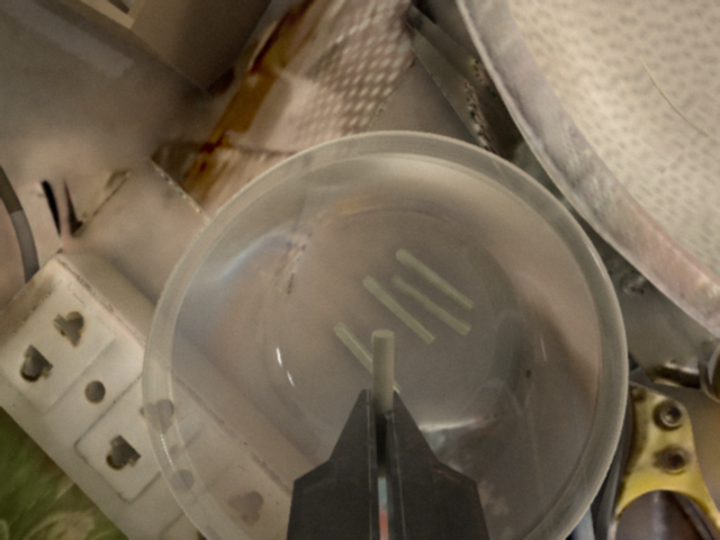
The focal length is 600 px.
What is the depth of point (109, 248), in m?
0.214
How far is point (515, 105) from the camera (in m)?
0.107
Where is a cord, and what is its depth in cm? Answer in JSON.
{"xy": [11, 199], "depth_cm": 20.1}
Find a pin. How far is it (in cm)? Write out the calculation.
Location: (385, 293)
Opposite edges: (364, 277), (433, 339)
Apparent size = sqrt((433 - 364)**2 + (339 - 277)**2) = 93 px
Physical size ~ 3.0 cm
Depth = focal length * physical size / apparent size = 600 * 3.0 / 93 = 19.4 cm
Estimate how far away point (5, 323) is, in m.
0.187
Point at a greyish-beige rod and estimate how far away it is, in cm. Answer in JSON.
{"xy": [348, 338], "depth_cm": 19.8}
